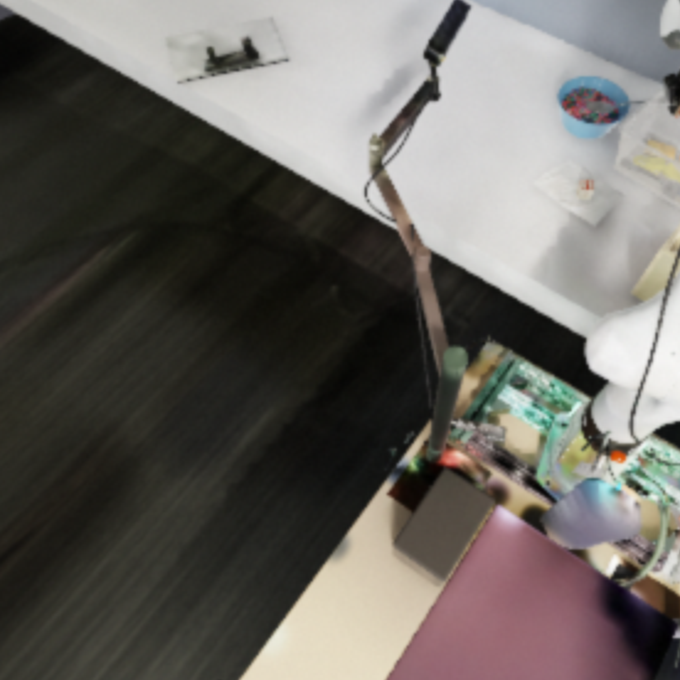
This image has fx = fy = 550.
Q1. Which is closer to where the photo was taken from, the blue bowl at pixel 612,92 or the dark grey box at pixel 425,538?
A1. dark grey box

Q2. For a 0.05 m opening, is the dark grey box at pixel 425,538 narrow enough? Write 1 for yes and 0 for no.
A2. 0

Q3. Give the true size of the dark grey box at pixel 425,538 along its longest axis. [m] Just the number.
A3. 0.184

